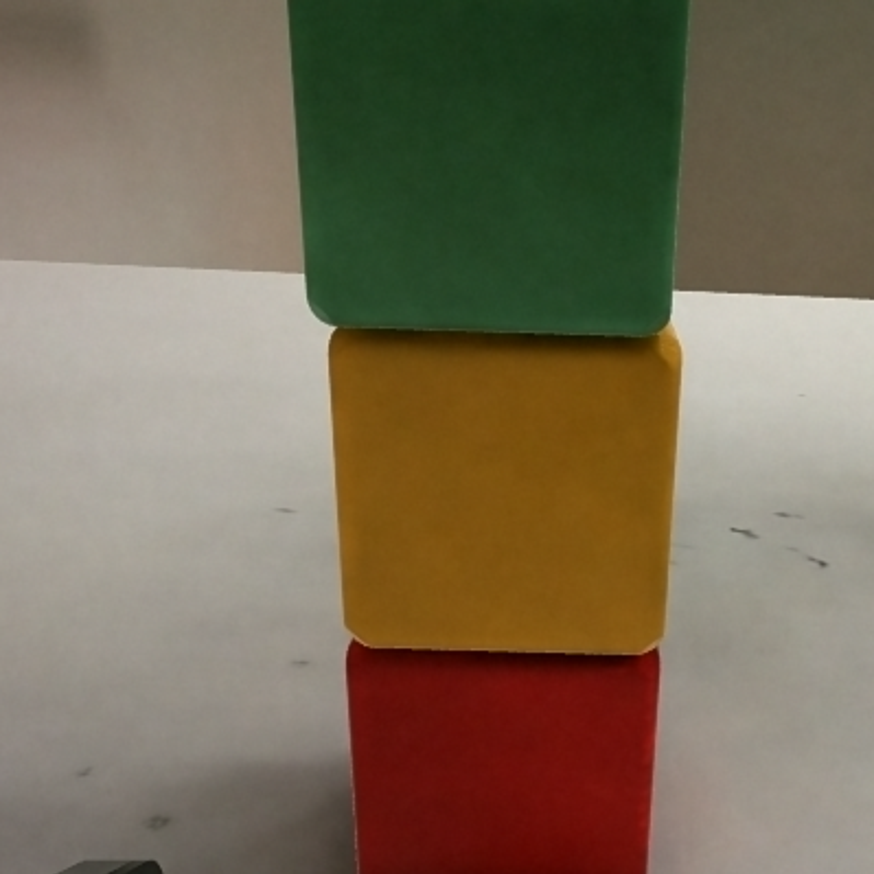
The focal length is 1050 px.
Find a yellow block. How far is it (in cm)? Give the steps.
Location: (474, 507)
Edge pixels: (335, 492), (674, 488)
Apparent size = sqrt((674 - 335)^2 + (492 - 488)^2) = 339 px
Real size ≈ 4.7 cm
Distance from the camera = focal length * real size / apparent size = 1050 * 4.7 / 339 = 14.6 cm
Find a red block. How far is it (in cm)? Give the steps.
Location: (513, 820)
Edge pixels: (350, 769), (654, 775)
Apparent size = sqrt((654 - 350)^2 + (775 - 769)^2) = 304 px
Real size ≈ 4.8 cm
Distance from the camera = focal length * real size / apparent size = 1050 * 4.8 / 304 = 16.6 cm
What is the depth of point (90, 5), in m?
1.015
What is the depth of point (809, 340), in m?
0.648
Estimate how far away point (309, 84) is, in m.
0.126
